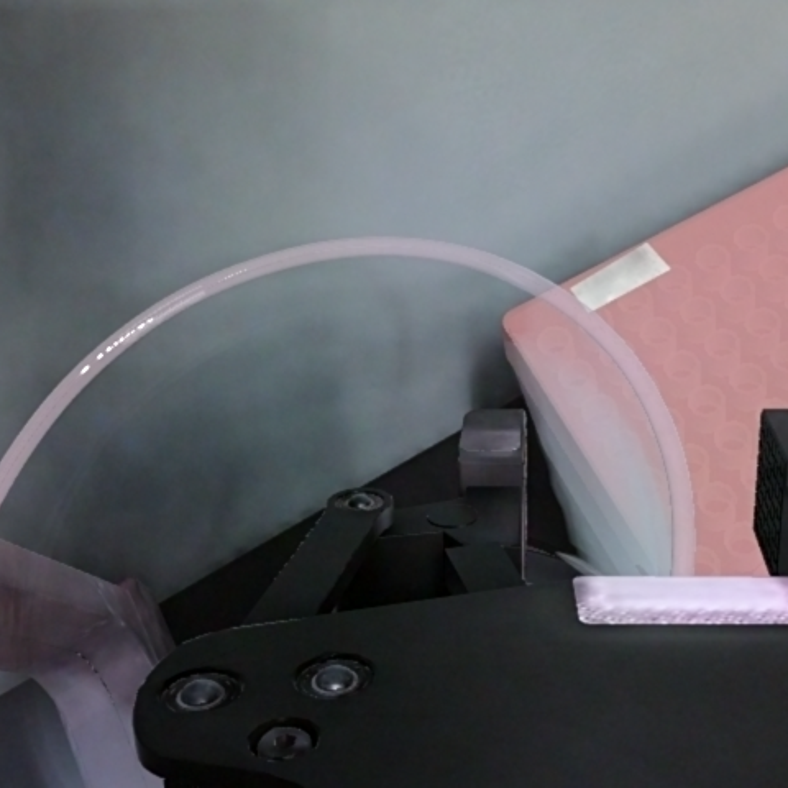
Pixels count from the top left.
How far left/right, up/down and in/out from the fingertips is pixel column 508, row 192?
left by 1.9 centimetres, up by 2.1 centimetres and forward by 9.0 centimetres

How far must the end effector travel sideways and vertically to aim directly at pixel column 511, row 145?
left by 1.8 centimetres and up by 3.1 centimetres

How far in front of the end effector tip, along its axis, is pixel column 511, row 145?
8.3 centimetres

